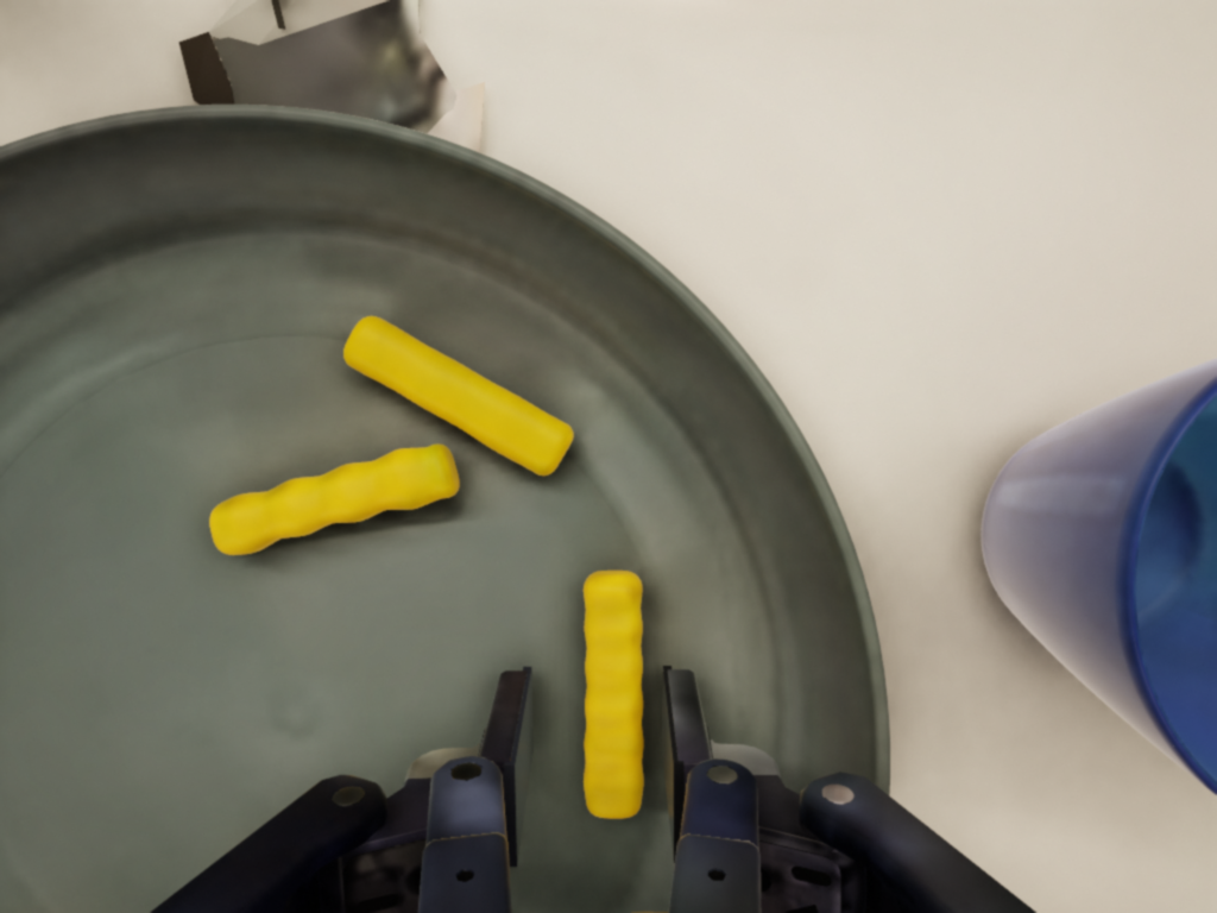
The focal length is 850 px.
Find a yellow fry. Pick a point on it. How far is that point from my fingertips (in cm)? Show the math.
Where the fingertips would meet: pixel (597, 709), depth ≈ 19.1 cm
Yellow fry: pixel (613, 619), depth ≈ 18.0 cm
Ahead = object depth − fingertip depth = 18.0 − 19.1 = -1.1 cm
Right of the fingertips ≈ 0.4 cm
Down from the fingertips ≈ -2.2 cm
Total distance = √(ahead² + right² + down²) = √((-1.1)² + 0.4² + (-2.2)²) = 2.5 cm
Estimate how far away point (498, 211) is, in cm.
17.0
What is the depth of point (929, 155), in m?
0.197
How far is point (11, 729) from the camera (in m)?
0.193
